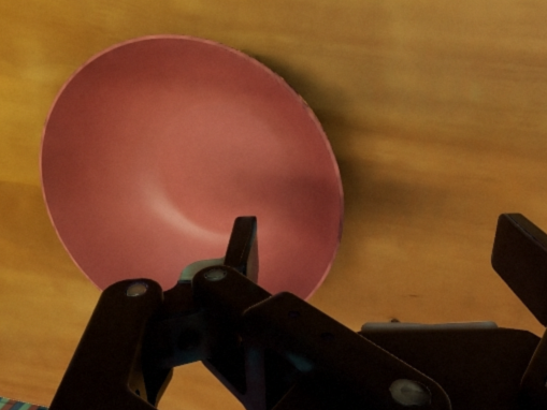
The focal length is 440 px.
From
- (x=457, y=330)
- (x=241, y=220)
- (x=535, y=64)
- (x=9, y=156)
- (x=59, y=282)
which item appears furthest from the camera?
(x=59, y=282)

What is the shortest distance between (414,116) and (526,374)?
0.675 ft

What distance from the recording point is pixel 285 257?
0.289m

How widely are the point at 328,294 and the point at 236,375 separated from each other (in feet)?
0.689

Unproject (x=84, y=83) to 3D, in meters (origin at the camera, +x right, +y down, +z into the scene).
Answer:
(-0.099, -0.064, 0.237)

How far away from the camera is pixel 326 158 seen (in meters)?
0.248

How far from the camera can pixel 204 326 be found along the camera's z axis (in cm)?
11.0

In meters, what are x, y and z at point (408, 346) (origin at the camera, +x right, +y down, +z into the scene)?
(0.027, 0.029, 0.088)

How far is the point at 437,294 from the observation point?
295mm

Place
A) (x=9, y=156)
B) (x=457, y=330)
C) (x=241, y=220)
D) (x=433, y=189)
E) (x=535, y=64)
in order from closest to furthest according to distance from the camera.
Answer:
1. (x=457, y=330)
2. (x=241, y=220)
3. (x=535, y=64)
4. (x=433, y=189)
5. (x=9, y=156)

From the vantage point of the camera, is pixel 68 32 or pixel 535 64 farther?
pixel 68 32

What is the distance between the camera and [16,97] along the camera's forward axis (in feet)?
1.027

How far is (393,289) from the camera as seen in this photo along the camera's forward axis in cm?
30.1

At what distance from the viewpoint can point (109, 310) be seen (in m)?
0.099

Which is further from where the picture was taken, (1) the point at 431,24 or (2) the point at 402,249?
(2) the point at 402,249

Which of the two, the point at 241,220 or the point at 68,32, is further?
the point at 68,32

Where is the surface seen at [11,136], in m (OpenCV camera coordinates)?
(-0.187, -0.049, 0.326)

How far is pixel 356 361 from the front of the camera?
0.076 m

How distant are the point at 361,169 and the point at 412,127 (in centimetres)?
3.9

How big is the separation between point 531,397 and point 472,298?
0.794 feet

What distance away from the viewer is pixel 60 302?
0.373 metres

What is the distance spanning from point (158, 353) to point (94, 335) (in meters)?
0.021

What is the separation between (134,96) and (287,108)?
0.305 ft
